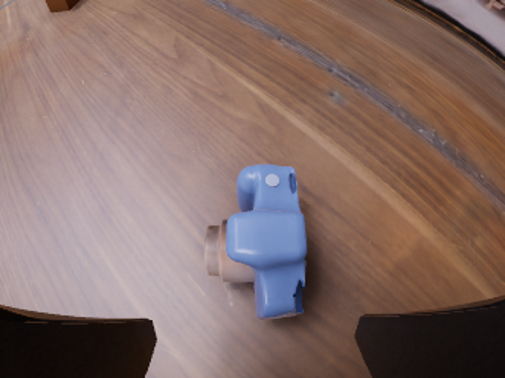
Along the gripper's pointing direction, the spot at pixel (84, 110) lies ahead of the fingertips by 0.171 m.
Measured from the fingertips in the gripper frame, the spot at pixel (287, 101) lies 0.033 m to the right, 0.072 m up and 0.174 m forward.
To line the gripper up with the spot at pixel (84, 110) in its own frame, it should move 0.151 m to the left and 0.067 m up.
